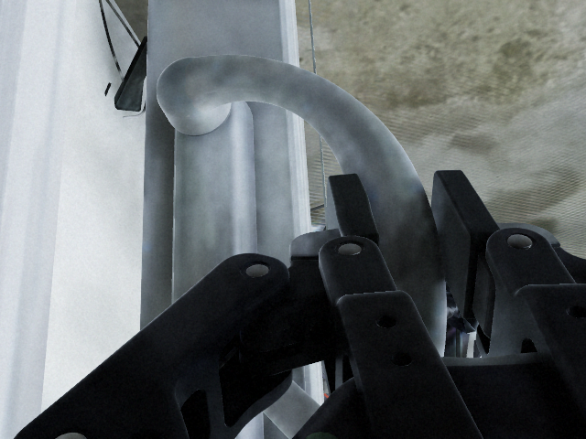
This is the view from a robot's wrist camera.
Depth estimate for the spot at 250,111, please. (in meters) I'd estimate 0.24 meters.
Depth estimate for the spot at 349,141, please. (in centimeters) About 18 centimeters.
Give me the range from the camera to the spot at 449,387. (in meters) Somewhere near 0.08 meters.
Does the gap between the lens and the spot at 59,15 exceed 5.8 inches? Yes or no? yes
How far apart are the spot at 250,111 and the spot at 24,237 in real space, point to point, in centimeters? approx 14 centimeters
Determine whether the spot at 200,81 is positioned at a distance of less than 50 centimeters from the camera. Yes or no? yes
